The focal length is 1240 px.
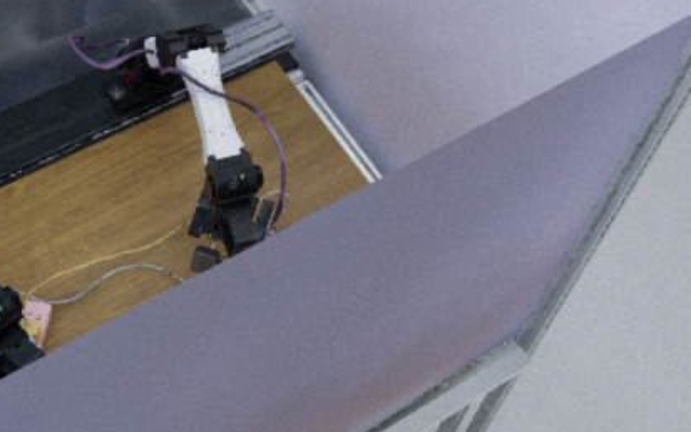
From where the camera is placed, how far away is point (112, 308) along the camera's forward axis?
2170 mm

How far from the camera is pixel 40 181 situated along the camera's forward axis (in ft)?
7.48

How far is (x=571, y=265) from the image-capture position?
6.504 ft

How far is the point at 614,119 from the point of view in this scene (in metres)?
1.59

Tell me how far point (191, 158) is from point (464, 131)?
54.8 cm

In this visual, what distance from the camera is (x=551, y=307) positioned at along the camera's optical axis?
2083mm

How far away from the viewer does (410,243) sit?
4.897ft

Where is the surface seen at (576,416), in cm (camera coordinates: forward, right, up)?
(299.6, 56.0, -48.5)

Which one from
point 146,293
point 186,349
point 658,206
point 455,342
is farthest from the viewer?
point 658,206

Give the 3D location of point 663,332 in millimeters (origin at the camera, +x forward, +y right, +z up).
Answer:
(3139, 812, -298)

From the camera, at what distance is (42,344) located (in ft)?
6.97

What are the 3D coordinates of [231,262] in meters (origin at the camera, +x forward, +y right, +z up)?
(1.218, -0.111, -0.045)

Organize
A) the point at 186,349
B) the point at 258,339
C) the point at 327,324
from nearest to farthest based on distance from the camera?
the point at 186,349, the point at 258,339, the point at 327,324

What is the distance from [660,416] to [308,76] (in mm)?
1246

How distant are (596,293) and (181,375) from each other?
6.469 feet

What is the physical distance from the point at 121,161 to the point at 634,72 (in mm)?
1134

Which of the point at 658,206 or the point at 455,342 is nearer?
the point at 455,342

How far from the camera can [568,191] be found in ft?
5.64

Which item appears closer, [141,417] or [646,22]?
[141,417]

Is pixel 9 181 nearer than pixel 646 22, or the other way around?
pixel 646 22

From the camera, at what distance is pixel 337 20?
7.605 feet

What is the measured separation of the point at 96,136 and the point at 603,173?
3.430ft

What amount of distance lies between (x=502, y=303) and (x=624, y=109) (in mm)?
521
